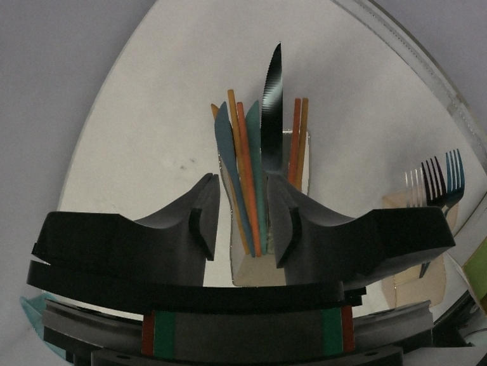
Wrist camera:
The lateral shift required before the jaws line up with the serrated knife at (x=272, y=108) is 0.9 inches to the right.
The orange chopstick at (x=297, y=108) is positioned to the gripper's right.
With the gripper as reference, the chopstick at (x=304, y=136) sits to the right.
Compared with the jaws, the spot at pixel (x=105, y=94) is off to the left.
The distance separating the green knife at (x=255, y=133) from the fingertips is 2.1 inches.
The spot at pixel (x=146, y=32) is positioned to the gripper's left.
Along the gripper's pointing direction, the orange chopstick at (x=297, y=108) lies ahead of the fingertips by 2.1 inches.
